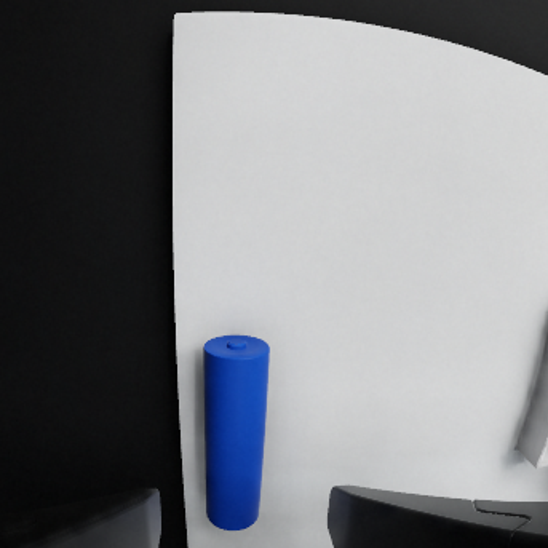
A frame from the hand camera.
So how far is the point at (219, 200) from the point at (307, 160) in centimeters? 2.1
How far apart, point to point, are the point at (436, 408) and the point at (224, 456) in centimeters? 6.2
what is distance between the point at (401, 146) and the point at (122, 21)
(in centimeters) 7.3
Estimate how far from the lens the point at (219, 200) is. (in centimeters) 8.6
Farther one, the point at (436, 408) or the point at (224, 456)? point at (436, 408)
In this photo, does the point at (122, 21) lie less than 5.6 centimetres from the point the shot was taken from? no
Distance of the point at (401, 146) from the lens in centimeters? 8.9
